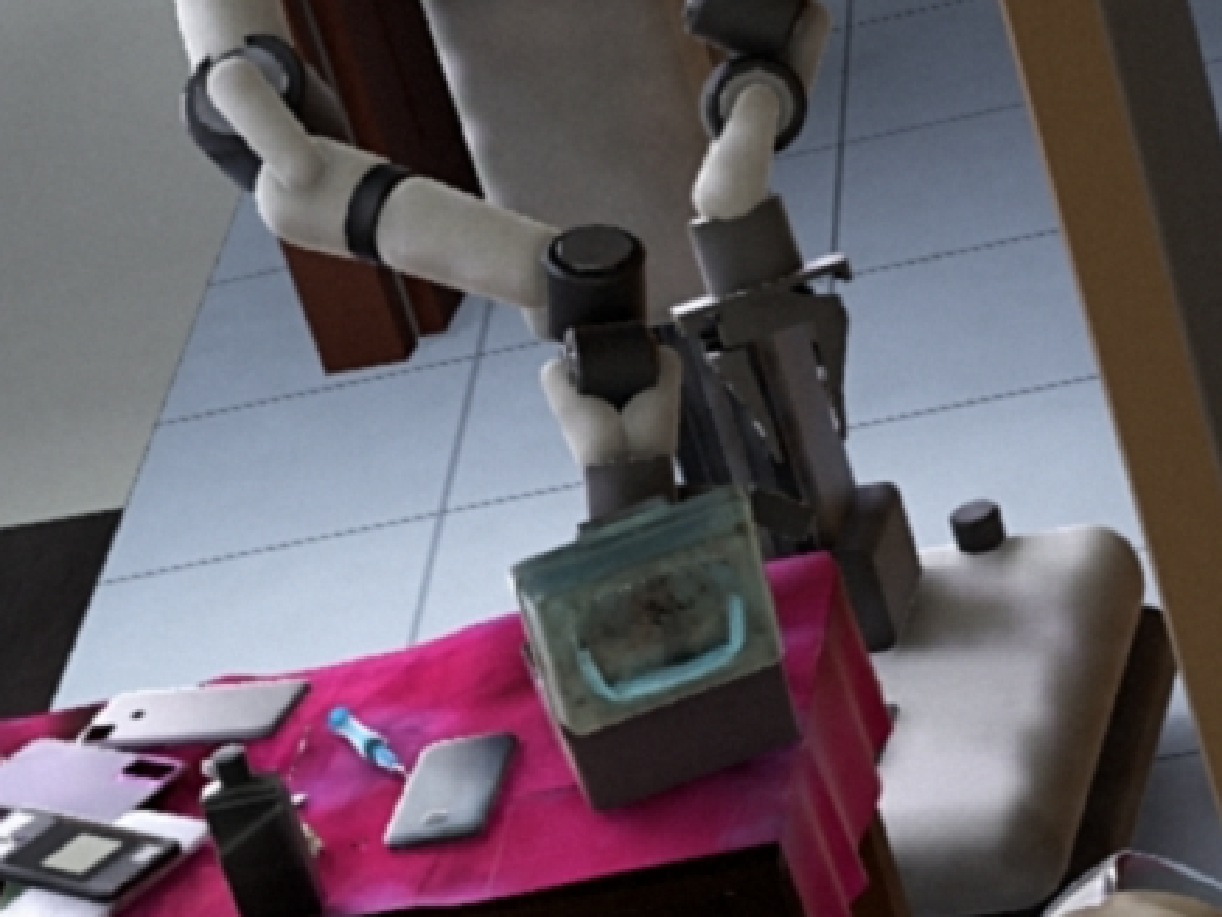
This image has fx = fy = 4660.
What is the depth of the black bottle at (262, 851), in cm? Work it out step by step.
Real size: about 5.5 cm
Edge pixels: (221, 866), (304, 836)
Size in the image = sqrt((304 - 221)^2 + (866 - 836)^2) = 88 px
Depth = focal length * real size / size in the image = 4660 * 5.5 / 88 = 291.2 cm
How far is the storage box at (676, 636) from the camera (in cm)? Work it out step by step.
Real size: about 15.3 cm
Edge pixels: (535, 688), (773, 602)
Size in the image = sqrt((773 - 535)^2 + (688 - 602)^2) = 253 px
Depth = focal length * real size / size in the image = 4660 * 15.3 / 253 = 281.8 cm
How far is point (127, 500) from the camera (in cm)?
476.5
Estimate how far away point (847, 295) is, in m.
4.70
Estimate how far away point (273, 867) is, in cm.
281.7
